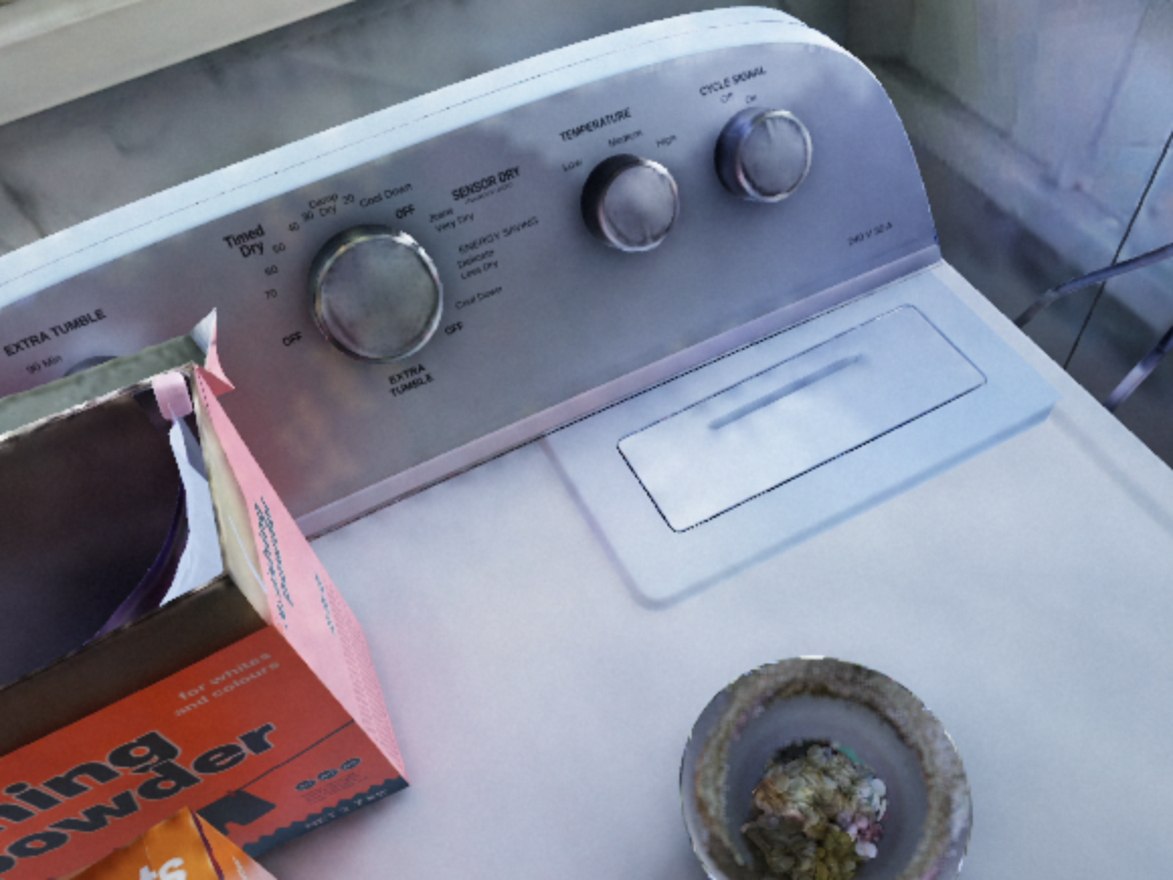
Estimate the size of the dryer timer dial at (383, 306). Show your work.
True span ≈ 7.2 cm
Edges: (335, 234), (414, 352)
Span in the image = √((414 - 335)² + (352 - 234)²) = 142 px
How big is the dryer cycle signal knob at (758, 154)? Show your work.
True span ≈ 5.6 cm
Edges: (714, 154), (810, 154)
Span in the image = 810 - 714 = 96 px
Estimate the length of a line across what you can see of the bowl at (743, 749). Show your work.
True span ≈ 12.3 cm
Edges: (699, 863), (950, 737)
Span in the image = √((950 - 699)² + (863 - 737)²) = 281 px
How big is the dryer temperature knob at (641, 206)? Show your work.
True span ≈ 5.6 cm
Edges: (582, 187), (677, 219)
Span in the image = √((677 - 582)² + (219 - 187)²) = 100 px
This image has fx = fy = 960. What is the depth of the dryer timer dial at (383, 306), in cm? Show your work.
Depth = focal length × true span / span in the image = 960 × 7.2 / 142 = 48.7 cm
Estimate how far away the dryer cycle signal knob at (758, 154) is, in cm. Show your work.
Depth = focal length × true span / span in the image = 960 × 5.6 / 96 = 56.0 cm
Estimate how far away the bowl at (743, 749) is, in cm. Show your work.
Depth = focal length × true span / span in the image = 960 × 12.3 / 281 = 42.0 cm
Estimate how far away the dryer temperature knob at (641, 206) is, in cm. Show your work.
Depth = focal length × true span / span in the image = 960 × 5.6 / 100 = 53.8 cm
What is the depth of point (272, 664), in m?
0.355
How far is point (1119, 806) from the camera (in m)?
0.453
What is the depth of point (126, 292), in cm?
48.3
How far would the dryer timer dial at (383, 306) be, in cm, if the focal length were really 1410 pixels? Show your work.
Depth = focal length × true span / span in the image = 1410 × 7.2 / 142 = 71.5 cm
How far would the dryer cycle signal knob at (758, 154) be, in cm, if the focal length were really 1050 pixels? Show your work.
Depth = focal length × true span / span in the image = 1050 × 5.6 / 96 = 61.2 cm
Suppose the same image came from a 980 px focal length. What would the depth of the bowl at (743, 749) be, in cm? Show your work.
Depth = focal length × true span / span in the image = 980 × 12.3 / 281 = 42.9 cm
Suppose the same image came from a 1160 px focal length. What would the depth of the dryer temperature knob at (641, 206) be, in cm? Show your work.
Depth = focal length × true span / span in the image = 1160 × 5.6 / 100 = 65.0 cm
